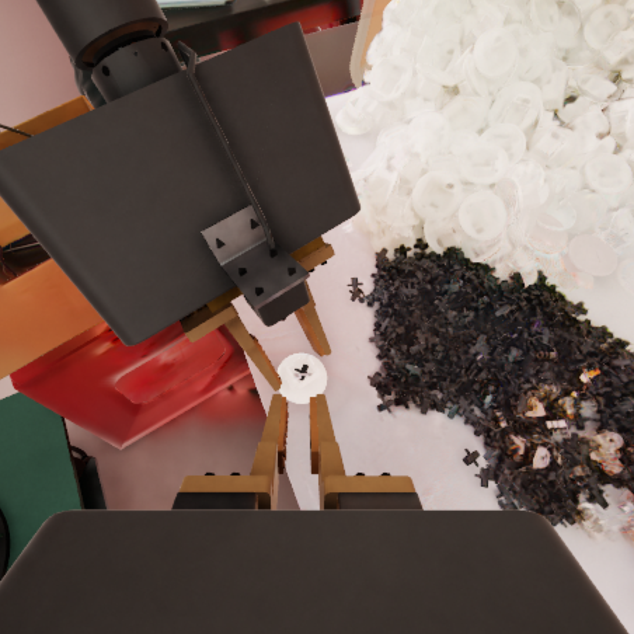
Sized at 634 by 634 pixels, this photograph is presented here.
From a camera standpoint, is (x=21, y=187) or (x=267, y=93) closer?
(x=21, y=187)

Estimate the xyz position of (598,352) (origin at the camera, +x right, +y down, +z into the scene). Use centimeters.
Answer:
(18.1, 2.3, 24.6)

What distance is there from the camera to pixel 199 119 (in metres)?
0.150

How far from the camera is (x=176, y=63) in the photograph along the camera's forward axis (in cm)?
15.1

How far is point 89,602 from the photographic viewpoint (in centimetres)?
7.6

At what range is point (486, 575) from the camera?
84 millimetres

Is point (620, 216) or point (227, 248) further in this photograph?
point (620, 216)

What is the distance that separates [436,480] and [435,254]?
0.500ft

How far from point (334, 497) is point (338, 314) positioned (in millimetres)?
159

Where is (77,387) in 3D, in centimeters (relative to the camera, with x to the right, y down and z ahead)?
(-43.5, 12.8, 65.3)

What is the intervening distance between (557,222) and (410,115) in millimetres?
133

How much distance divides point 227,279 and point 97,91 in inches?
47.38

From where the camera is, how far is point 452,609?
0.078 metres

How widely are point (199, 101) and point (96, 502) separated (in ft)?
2.818

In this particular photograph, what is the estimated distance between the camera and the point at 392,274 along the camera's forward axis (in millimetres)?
265

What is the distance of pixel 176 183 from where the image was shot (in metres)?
0.152

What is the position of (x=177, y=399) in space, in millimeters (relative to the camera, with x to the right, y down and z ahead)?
(-341, 200, 889)

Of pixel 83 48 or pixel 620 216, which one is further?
pixel 620 216

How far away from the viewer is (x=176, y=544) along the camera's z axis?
88 mm

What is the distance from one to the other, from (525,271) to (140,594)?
0.918 feet

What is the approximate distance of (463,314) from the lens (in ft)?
0.834

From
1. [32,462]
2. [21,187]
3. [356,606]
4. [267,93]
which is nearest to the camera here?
[356,606]

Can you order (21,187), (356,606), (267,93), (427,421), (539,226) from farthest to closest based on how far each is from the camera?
(539,226)
(427,421)
(267,93)
(21,187)
(356,606)
